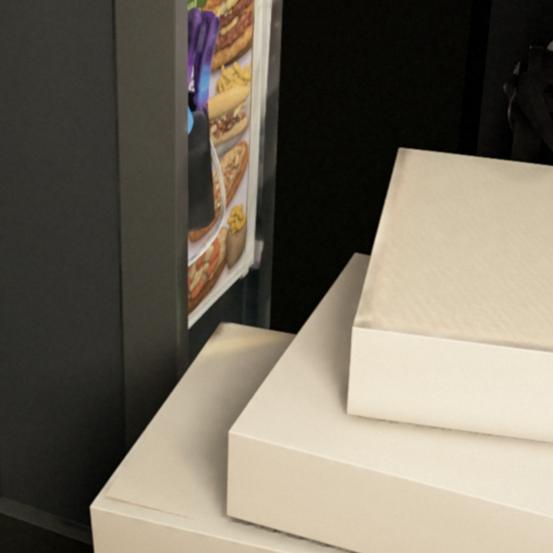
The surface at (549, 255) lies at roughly 1058 millimeters from the camera.
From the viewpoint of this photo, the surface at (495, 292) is 1016 millimeters away.
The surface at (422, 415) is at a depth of 998 millimeters.
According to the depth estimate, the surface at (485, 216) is 1097 millimeters from the camera.
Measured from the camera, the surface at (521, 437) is 994 millimeters away.
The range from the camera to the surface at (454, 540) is 968 millimeters.
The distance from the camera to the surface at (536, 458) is 981 millimeters.
